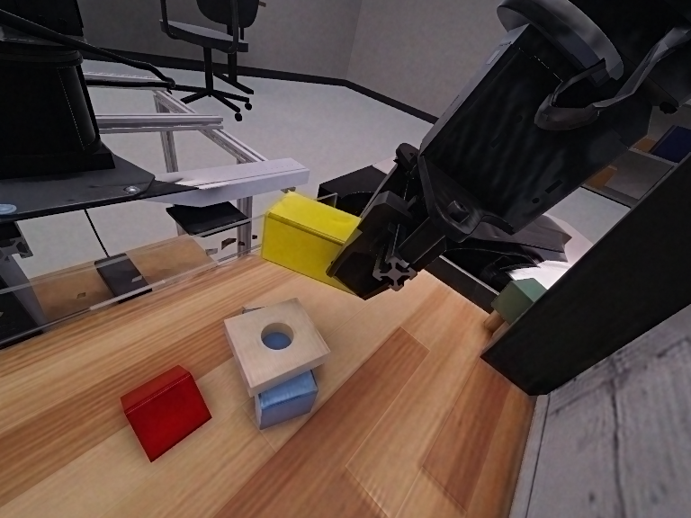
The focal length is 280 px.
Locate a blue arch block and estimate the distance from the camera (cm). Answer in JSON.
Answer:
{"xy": [282, 400], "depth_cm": 13.4}

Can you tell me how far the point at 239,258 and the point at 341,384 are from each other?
137 mm

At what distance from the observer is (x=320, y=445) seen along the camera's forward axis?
149mm

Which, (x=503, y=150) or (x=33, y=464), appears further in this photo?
(x=33, y=464)

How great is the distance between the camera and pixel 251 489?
129mm

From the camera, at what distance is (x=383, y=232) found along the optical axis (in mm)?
92

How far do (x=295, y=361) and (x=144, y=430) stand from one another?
73 millimetres

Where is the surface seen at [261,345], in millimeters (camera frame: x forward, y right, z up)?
(142, -43, -45)

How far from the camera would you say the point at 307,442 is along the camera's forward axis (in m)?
0.148

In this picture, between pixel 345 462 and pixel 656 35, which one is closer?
pixel 656 35

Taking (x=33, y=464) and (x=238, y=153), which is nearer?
(x=33, y=464)

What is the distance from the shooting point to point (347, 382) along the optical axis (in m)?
0.179

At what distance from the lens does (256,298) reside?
0.700 feet

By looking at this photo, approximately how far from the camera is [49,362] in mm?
148

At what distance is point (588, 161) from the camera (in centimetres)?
8.2

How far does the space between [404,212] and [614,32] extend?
0.064 meters

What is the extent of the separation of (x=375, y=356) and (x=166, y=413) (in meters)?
0.127

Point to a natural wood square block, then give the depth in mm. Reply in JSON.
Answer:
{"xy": [281, 366], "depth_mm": 136}

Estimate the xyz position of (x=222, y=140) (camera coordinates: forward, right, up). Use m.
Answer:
(0.459, -0.205, 0.197)

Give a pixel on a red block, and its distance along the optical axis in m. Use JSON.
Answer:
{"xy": [155, 423], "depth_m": 0.129}
